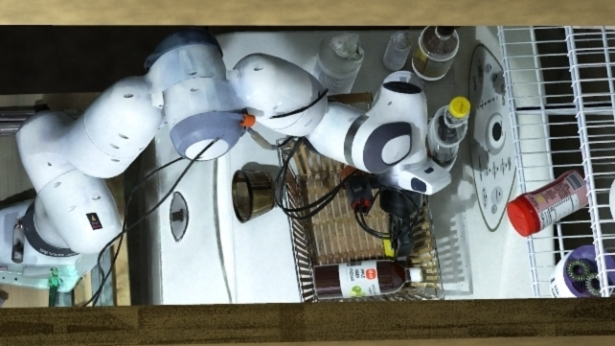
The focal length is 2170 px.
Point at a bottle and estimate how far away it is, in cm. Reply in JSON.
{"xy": [443, 51], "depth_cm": 389.8}
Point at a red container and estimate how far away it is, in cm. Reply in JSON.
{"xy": [554, 205], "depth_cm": 357.8}
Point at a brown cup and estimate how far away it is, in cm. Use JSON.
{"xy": [245, 196], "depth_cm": 389.9}
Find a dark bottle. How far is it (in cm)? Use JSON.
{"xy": [364, 285], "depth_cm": 380.9}
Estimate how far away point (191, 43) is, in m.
3.40
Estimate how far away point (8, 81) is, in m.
4.87
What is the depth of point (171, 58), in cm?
339.2
